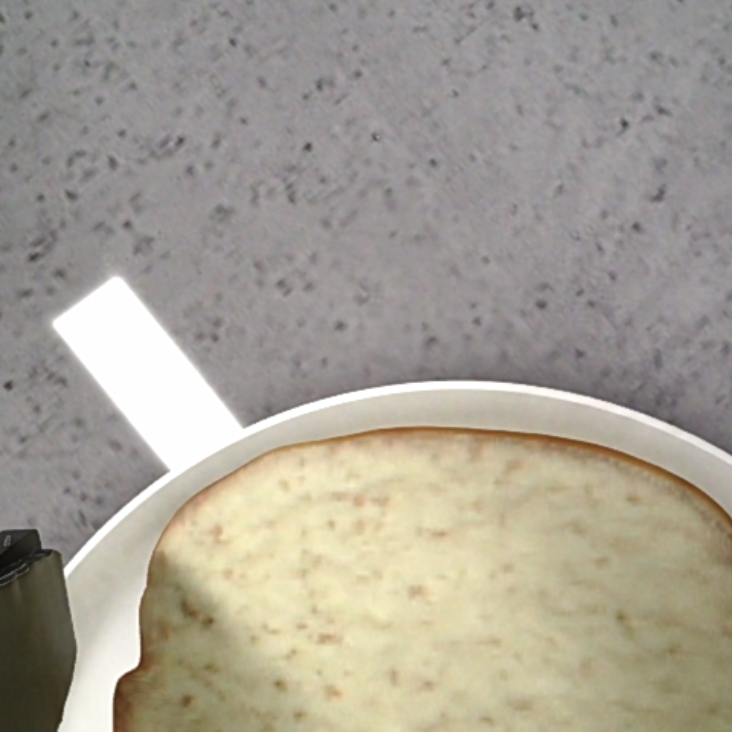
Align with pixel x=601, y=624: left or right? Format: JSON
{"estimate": "right"}
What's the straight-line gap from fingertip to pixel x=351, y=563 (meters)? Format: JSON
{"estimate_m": 0.019}
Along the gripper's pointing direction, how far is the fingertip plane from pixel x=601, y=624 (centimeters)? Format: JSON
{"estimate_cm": 0.7}
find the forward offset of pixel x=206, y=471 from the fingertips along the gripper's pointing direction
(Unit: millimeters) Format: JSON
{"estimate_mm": 40}
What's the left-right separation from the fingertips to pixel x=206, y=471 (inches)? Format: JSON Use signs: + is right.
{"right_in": -1.5}
